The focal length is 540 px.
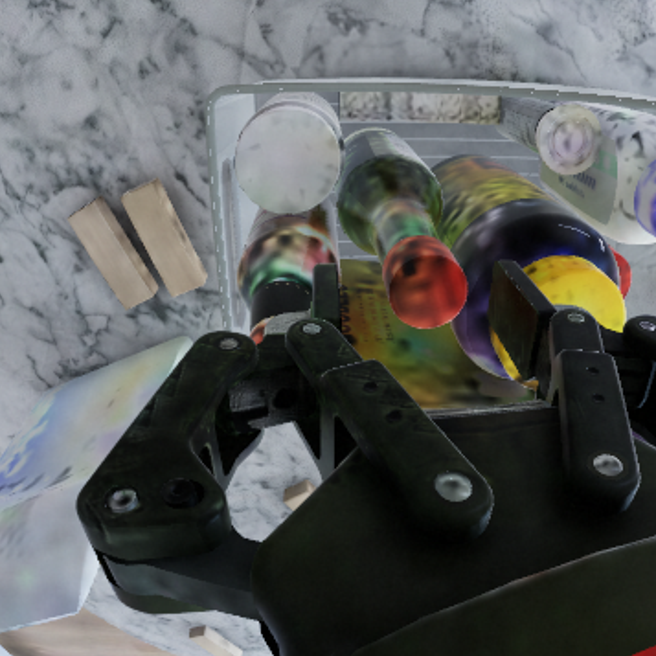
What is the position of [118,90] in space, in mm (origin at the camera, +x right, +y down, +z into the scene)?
(-132, -144, 296)

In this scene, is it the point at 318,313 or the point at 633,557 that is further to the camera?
the point at 318,313

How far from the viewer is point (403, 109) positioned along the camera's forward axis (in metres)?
0.28

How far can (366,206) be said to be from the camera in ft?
0.71

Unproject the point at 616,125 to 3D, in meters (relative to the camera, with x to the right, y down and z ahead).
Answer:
(0.137, -0.092, 0.218)

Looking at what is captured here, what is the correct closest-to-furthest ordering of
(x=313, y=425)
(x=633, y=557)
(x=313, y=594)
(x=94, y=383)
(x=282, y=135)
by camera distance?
(x=633, y=557) < (x=313, y=594) < (x=313, y=425) < (x=282, y=135) < (x=94, y=383)

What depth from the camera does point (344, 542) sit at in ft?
0.24

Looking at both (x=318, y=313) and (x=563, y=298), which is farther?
(x=563, y=298)

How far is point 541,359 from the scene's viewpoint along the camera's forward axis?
134 mm

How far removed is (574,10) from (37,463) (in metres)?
0.44

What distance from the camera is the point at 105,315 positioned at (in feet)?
1.22

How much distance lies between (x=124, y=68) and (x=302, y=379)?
0.879 feet

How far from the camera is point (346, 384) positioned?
0.314 ft

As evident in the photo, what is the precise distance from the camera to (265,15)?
27.7cm

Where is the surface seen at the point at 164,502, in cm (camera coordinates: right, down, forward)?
(-2.4, 2.7, 7.6)

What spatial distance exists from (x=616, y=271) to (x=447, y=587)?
18.7cm

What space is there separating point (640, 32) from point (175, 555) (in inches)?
14.96

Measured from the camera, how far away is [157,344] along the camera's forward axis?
38.5 centimetres

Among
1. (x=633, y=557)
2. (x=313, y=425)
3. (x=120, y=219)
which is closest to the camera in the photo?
(x=633, y=557)

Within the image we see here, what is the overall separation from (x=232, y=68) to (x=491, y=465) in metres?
0.28

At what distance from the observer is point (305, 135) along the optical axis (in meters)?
0.22

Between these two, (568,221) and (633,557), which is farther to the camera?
(568,221)

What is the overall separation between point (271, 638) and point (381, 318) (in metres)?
0.22
